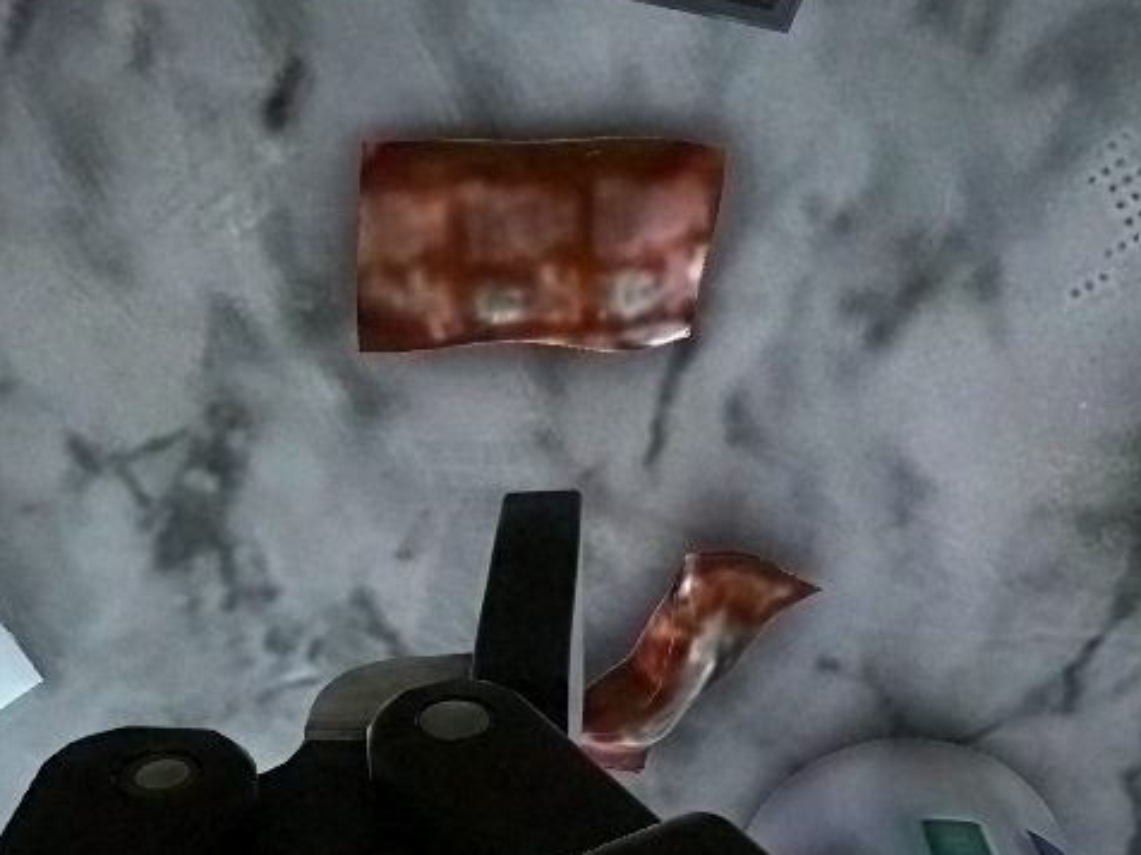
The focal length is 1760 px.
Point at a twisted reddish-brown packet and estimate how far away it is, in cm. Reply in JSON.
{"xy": [667, 652], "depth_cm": 31.1}
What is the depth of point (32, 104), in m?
0.301
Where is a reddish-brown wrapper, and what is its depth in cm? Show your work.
Location: (614, 279)
Opposite edges: (357, 244), (709, 244)
Apparent span = 709 - 357 = 352 px
Actual span: about 6.0 cm
Depth = focal length * actual span / apparent span = 1760 * 6.0 / 352 = 30.0 cm
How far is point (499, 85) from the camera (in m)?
0.300
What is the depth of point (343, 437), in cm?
32.1
